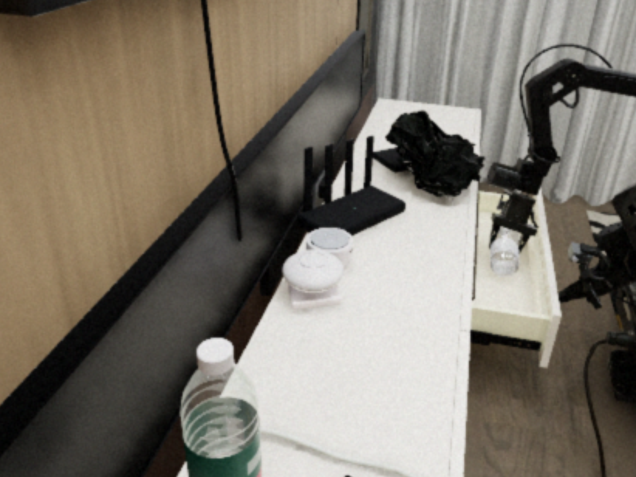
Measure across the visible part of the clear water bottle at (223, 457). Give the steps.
Physical size ≈ 6.8 cm
Edges: (185, 462), (261, 453)
Size in the image = √((261 - 185)² + (462 - 453)²) = 77 px
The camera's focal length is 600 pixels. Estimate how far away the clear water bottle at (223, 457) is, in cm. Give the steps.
Depth = focal length × physical size / size in the image = 600 × 6.8 / 77 = 53.0 cm
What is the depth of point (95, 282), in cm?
57.3
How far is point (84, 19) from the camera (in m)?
0.503
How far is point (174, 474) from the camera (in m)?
0.827
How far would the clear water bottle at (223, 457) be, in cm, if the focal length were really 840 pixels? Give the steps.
Depth = focal length × physical size / size in the image = 840 × 6.8 / 77 = 74.2 cm
